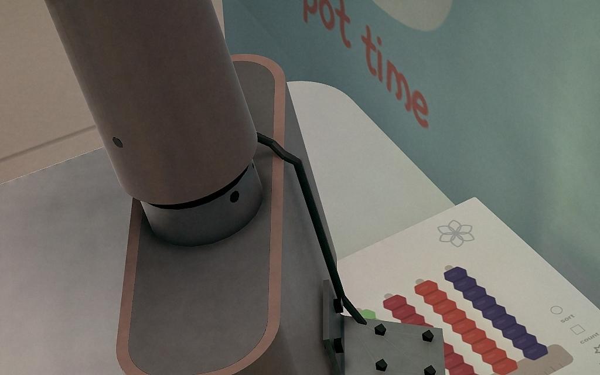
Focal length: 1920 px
Give the depth of the spot at pixel <219, 240> relative to the camera. In centimeters, please.
57.2 cm

Say how far the spot at pixel <153, 88> is from the spot at pixel <419, 183>. In centimeters, please.
48.2 cm

Under 60 cm from the camera, the spot at pixel <419, 183>?
no

